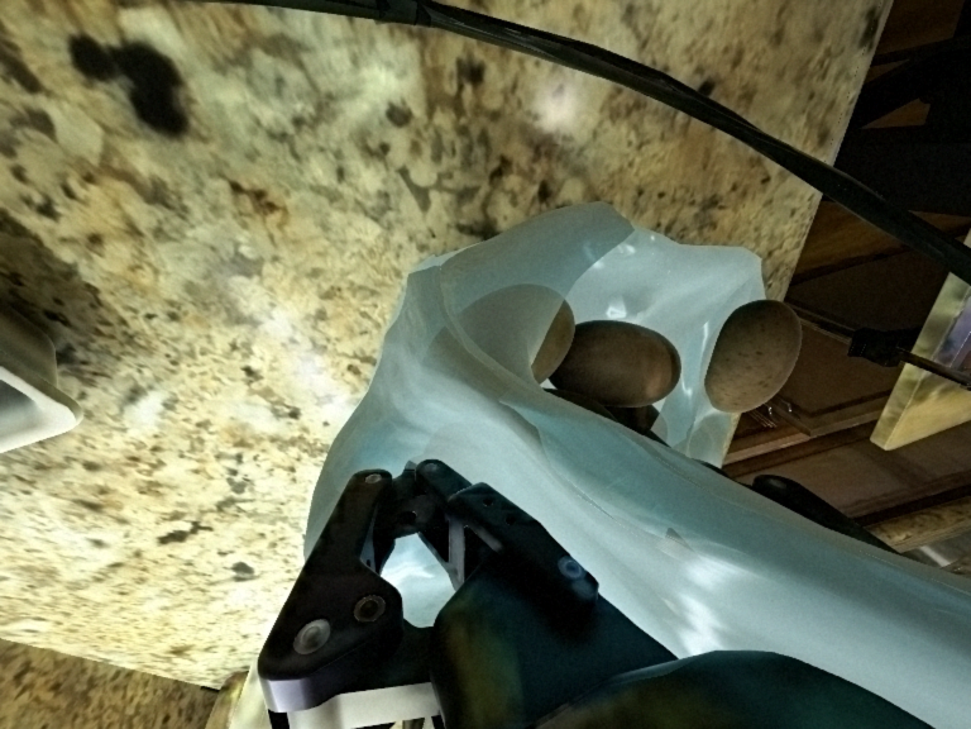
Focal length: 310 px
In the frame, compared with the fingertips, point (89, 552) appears lower.
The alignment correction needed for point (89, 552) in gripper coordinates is 30.3cm to the left and 10.1cm down.
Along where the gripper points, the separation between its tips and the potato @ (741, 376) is 0.6cm.
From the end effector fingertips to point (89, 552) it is 32.1cm.
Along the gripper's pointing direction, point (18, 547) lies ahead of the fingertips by 1.5cm.
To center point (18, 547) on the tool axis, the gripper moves 33.2cm to the left and 8.7cm down.
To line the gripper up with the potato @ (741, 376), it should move 11.1cm to the right and 2.9cm up.
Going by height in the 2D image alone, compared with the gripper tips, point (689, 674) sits lower.
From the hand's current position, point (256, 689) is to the left.
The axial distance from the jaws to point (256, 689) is 8.3cm.
